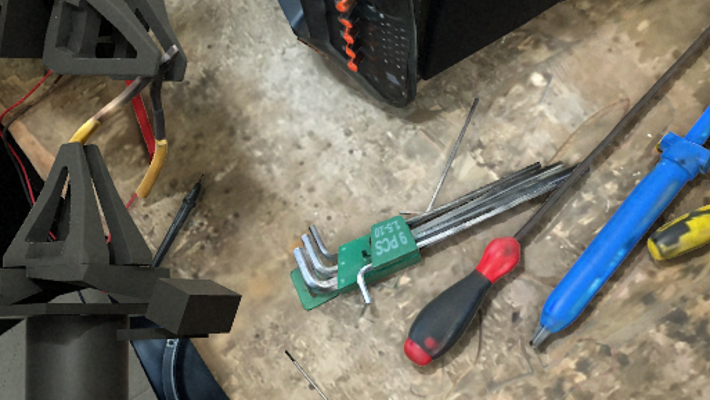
| measured depth of the blue solder sucker @ (x=554, y=316) | 0.68 metres |
| point (x=230, y=382) z-depth | 0.73 metres |
| point (x=450, y=355) camera range | 0.70 metres |
| distance between point (x=166, y=381) and the blue solder sucker @ (x=554, y=316) | 0.51 metres |
